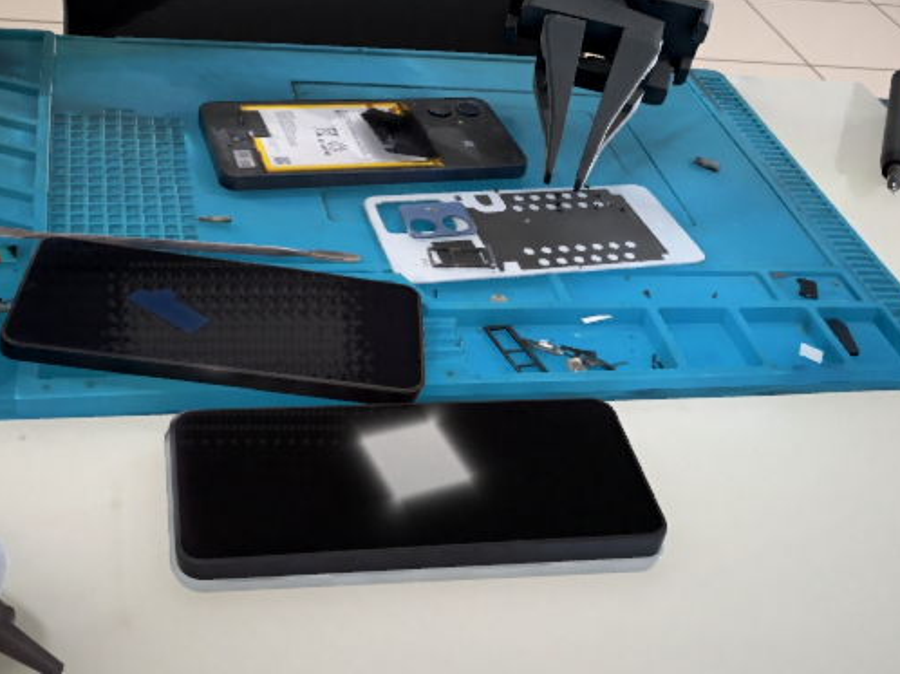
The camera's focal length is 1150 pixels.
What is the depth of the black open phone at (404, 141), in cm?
62.4
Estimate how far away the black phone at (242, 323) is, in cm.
45.4
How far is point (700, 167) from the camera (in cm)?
65.3
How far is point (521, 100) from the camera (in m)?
0.688
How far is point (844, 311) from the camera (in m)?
0.550
